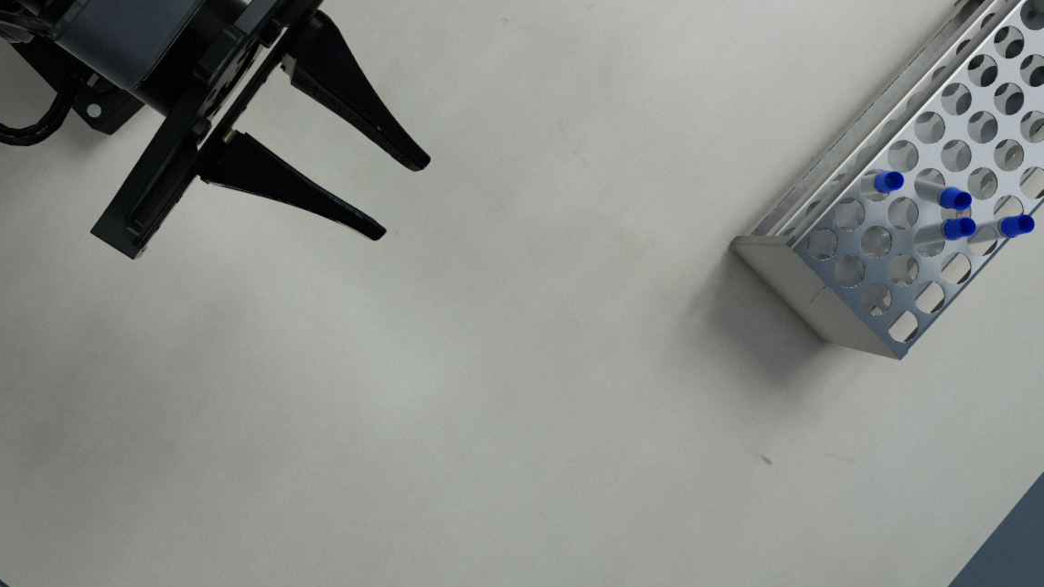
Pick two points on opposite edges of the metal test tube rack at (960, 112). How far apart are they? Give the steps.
Physical size: about 11.8 cm
Edge pixels: (874, 93), (998, 210)
Apparent size = sqrt((998 - 874)^2 + (210 - 93)^2) = 170 px
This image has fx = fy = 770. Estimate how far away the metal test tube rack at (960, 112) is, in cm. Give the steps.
Distance = focal length * physical size / apparent size = 770 * 11.8 / 170 = 53.4 cm
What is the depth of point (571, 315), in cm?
57.5
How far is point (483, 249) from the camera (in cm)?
56.8
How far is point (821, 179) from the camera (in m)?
0.54
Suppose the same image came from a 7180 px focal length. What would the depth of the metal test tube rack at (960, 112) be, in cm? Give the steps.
Distance = focal length * physical size / apparent size = 7180 * 11.8 / 170 = 498.4 cm
